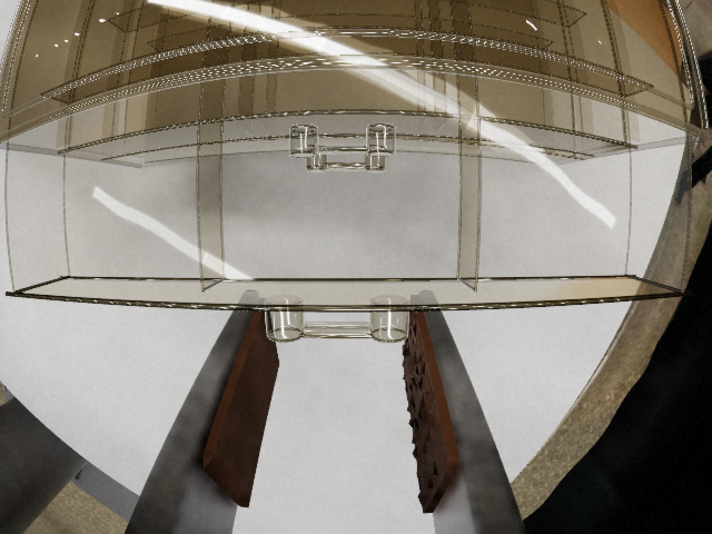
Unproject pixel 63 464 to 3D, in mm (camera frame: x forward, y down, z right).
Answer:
(292, 279, -412)

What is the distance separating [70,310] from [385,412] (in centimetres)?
21.8

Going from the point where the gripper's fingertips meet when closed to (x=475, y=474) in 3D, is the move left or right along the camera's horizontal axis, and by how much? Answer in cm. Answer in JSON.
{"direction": "right", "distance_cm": 2.2}

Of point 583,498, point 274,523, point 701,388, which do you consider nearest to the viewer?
point 274,523

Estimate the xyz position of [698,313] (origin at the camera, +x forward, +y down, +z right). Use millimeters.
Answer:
(689, 150, 1109)

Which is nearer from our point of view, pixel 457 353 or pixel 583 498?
pixel 457 353

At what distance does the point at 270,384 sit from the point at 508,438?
7.02 inches

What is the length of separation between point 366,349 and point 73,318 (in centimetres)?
19.8

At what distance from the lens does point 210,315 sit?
0.172 metres

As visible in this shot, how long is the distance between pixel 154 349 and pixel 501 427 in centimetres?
22.0

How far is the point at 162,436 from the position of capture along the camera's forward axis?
0.187 meters

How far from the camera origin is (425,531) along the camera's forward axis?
0.202 meters

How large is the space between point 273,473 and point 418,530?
0.400ft

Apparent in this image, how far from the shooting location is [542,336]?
0.174 m

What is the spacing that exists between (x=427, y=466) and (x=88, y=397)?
0.256 meters

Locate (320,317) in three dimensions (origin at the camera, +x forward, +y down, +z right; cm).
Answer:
(17.2, 2.6, -1.8)

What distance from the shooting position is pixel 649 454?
63.0 centimetres

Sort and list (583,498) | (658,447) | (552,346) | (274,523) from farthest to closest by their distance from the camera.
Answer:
(583,498)
(658,447)
(274,523)
(552,346)

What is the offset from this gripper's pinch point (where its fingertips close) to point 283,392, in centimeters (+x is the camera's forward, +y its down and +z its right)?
(8.7, 5.3, -3.6)

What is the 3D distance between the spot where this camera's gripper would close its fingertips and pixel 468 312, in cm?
10.2

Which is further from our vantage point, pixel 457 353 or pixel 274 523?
pixel 274 523

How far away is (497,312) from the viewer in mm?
171

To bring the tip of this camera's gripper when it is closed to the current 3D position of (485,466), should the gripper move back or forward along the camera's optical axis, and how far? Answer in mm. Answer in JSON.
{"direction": "back", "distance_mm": 50}

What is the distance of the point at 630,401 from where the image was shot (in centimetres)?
80.2

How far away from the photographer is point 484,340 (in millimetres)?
174

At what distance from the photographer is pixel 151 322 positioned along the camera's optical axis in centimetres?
17.3

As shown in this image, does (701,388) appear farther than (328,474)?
Yes
